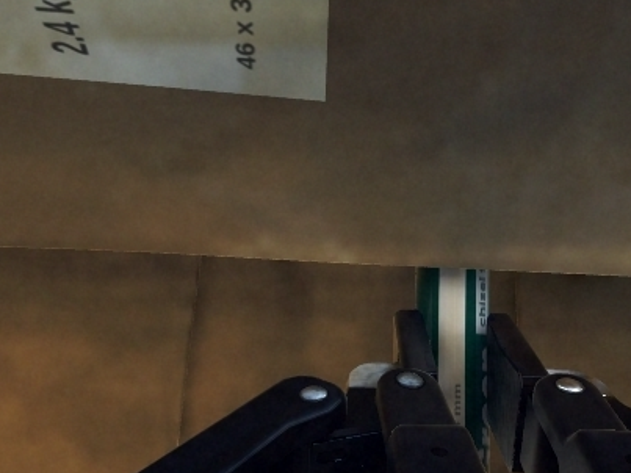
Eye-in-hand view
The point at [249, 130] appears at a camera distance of 12.2 cm.
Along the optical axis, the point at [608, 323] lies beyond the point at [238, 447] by 12.4 cm.
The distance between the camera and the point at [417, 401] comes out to 12.0 cm.
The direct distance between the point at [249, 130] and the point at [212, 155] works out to 1.1 cm.
